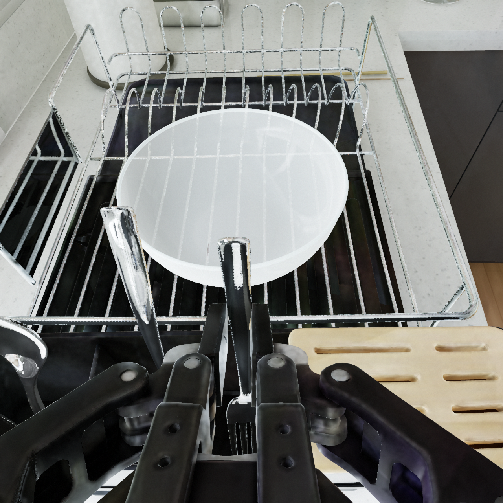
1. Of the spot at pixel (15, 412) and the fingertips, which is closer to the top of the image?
the fingertips
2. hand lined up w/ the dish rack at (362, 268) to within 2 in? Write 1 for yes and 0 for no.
0
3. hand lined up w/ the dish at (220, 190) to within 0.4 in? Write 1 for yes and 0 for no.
0
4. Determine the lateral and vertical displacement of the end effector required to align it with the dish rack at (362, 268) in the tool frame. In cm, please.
right by 10.6, then down by 5.4
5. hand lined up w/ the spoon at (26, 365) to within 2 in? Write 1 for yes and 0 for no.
0
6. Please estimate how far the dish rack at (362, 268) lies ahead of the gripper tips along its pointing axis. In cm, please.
18.6
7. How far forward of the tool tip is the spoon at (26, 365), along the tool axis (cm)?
2.1
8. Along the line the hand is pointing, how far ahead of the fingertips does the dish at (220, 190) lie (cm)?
23.3
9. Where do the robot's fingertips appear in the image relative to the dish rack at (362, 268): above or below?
below
